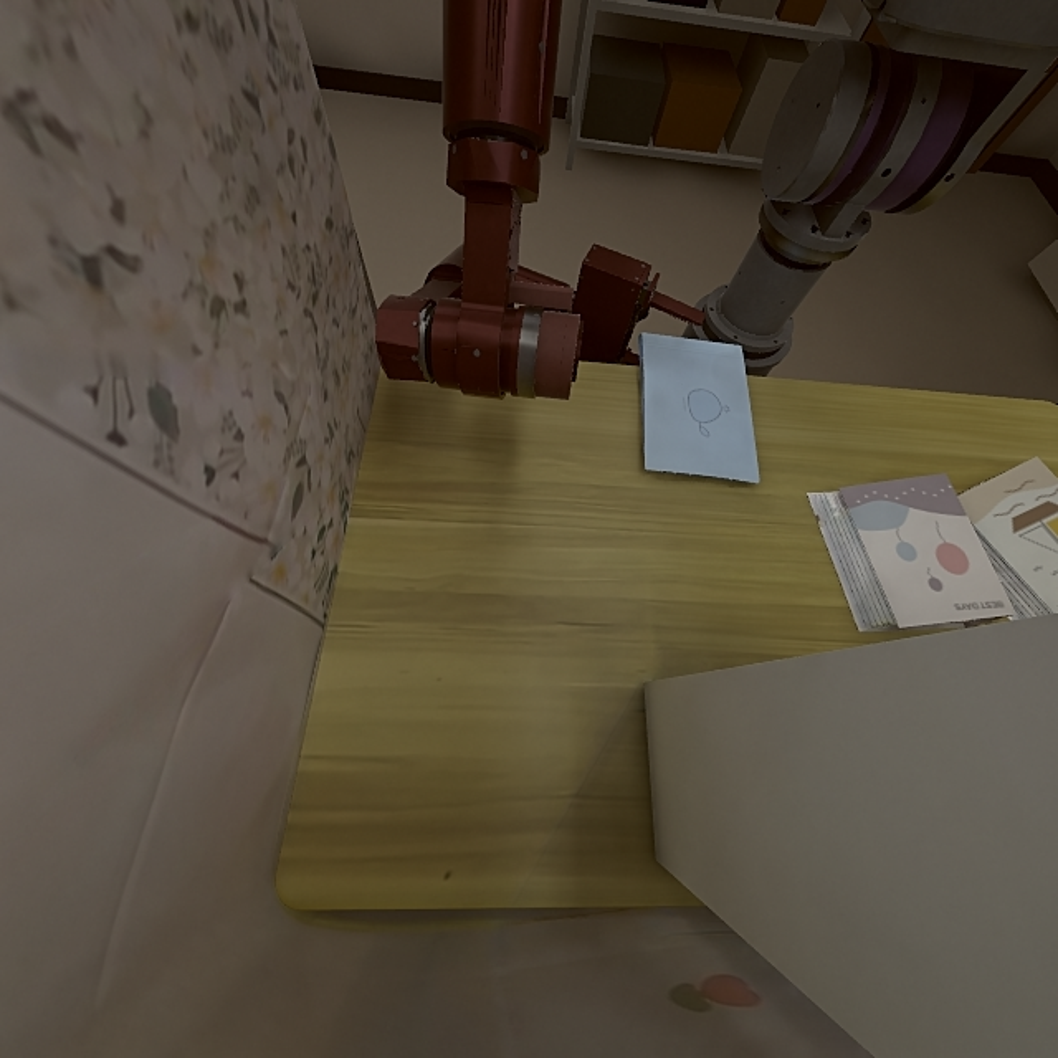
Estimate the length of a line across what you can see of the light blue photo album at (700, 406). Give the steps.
Actual size: about 15.0 cm
Endpoints: (641, 410), (750, 404)
Size in the image = sqrt((750 - 641)^2 + (410 - 404)^2) = 109 px
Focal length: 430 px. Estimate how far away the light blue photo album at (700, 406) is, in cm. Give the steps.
Depth = focal length * actual size / size in the image = 430 * 15.0 / 109 = 59.2 cm
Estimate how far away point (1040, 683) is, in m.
0.12
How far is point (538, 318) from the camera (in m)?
0.32
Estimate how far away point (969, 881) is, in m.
0.14
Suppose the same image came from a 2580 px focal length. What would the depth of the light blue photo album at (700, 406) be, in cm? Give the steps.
Depth = focal length * actual size / size in the image = 2580 * 15.0 / 109 = 355.0 cm
